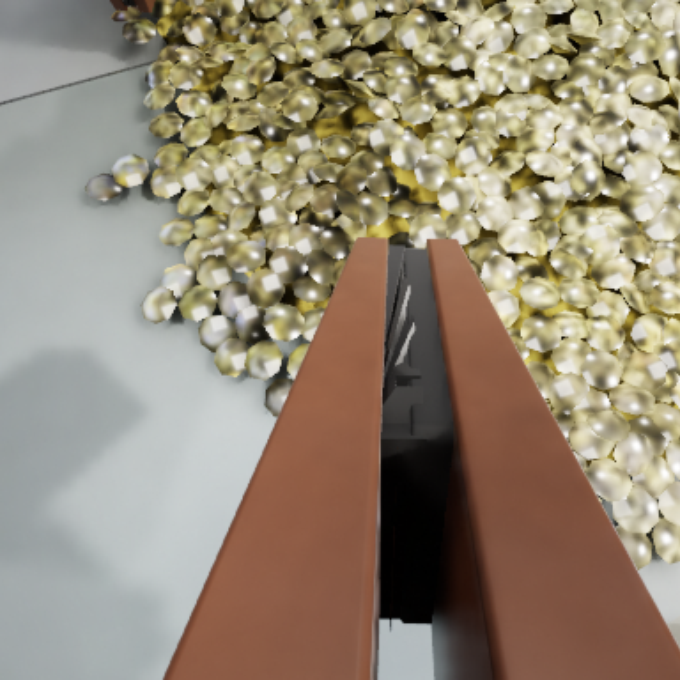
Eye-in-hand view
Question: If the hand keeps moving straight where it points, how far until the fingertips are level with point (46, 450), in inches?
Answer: 1.9 in

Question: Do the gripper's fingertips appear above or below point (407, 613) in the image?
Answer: above

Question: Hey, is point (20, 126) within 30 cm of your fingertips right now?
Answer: yes

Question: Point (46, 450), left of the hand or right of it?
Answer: left

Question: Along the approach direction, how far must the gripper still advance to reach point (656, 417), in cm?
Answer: 5.2 cm

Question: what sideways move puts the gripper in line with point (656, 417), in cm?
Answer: right: 7.9 cm

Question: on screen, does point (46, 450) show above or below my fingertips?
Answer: below

